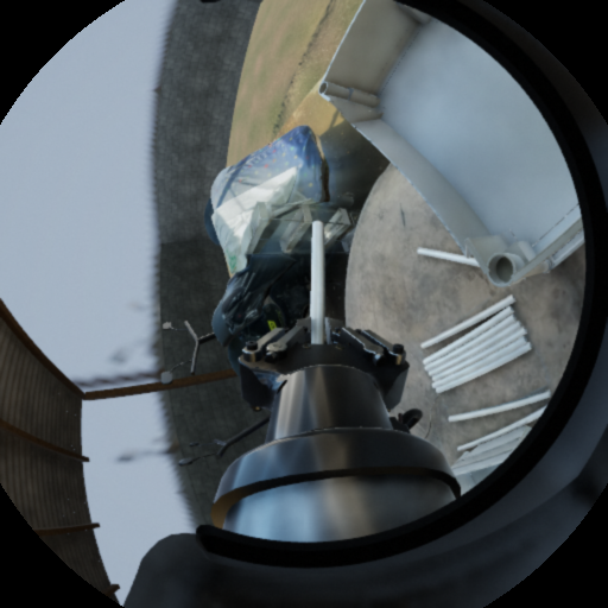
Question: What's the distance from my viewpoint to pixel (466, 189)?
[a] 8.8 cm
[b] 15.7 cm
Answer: [b]

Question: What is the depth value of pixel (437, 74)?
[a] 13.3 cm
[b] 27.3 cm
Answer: [a]

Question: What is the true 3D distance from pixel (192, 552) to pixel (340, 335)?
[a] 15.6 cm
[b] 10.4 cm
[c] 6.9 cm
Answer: [a]

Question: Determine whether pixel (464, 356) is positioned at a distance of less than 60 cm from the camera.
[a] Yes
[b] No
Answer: [a]

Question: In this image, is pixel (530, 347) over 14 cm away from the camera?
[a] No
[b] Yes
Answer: [b]

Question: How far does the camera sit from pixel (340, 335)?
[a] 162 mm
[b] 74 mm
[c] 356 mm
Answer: [a]

